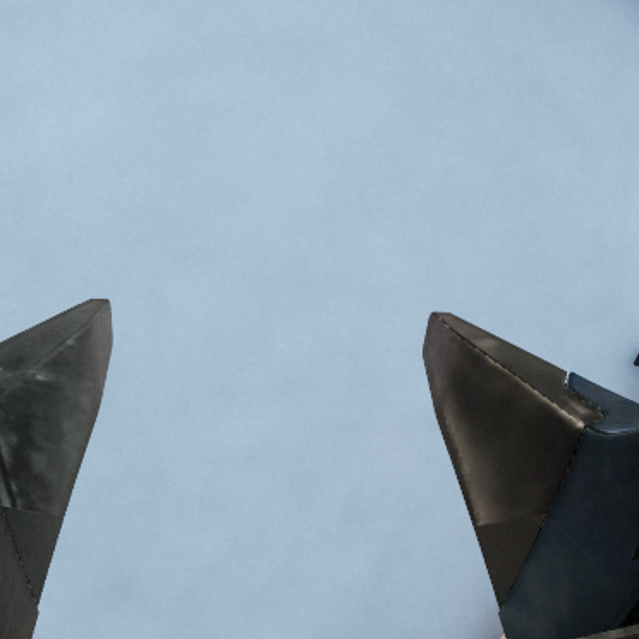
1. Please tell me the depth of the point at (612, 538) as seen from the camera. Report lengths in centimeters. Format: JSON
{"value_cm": 6.0}
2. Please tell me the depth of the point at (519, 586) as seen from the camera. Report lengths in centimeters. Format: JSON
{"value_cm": 7.8}
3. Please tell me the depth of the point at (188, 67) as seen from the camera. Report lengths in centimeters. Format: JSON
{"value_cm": 28.1}
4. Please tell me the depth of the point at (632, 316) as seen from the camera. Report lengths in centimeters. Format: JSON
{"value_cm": 32.5}
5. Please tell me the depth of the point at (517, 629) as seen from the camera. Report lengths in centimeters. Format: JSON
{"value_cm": 7.7}
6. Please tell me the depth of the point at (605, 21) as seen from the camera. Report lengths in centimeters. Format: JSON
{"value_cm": 33.8}
